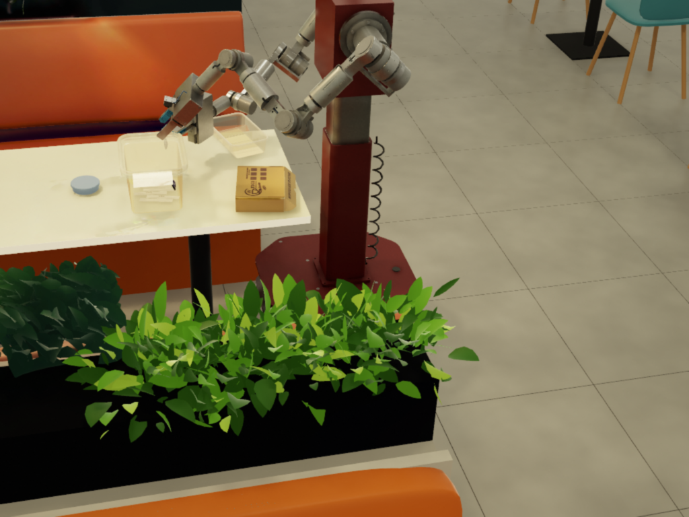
Find the distance between the blue disc at (86, 184) and the camera.
Options: 45.0 feet | 21.5 feet | 94.2 feet | 10.2 feet
10.2 feet
How much is the distance from the clear tray at (250, 135) to the plastic storage box lid at (153, 149)?
Options: 3.1 feet | 1.5 feet
1.5 feet
the depth at the plastic storage box lid at (153, 149)?
Options: 10.1 feet | 14.2 feet | 19.9 feet
10.1 feet
Between the surface at (397, 67) and the brown cardboard box at (250, 180), what's the distance?
Options: 6.8 feet | 12.2 feet | 2.1 feet | 3.8 feet
2.1 feet
What is the depth value of the surface at (397, 67)?
Options: 9.0 feet | 3.0 feet | 4.4 feet | 6.3 feet
9.0 feet
quick check: the surface at (303, 273) or the surface at (361, 29) closer to cam?
Options: the surface at (303, 273) | the surface at (361, 29)
the surface at (361, 29)
